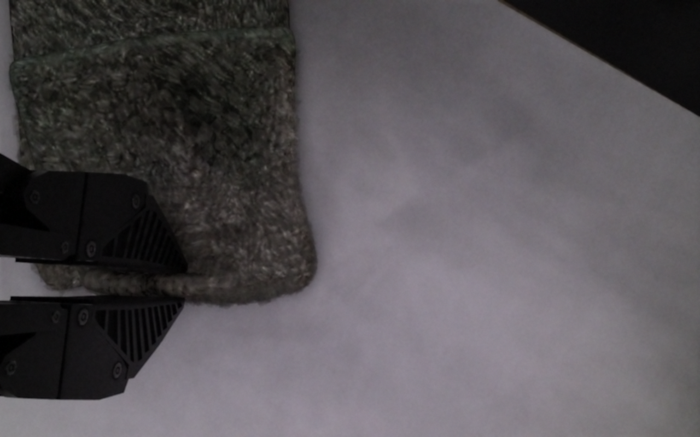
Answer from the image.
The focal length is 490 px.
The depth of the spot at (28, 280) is 23.6 centimetres.
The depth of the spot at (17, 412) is 23.9 centimetres.
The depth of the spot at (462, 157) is 23.3 centimetres.
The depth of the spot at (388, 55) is 23.1 centimetres.
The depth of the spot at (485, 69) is 23.2 centimetres.
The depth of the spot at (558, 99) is 23.2 centimetres.
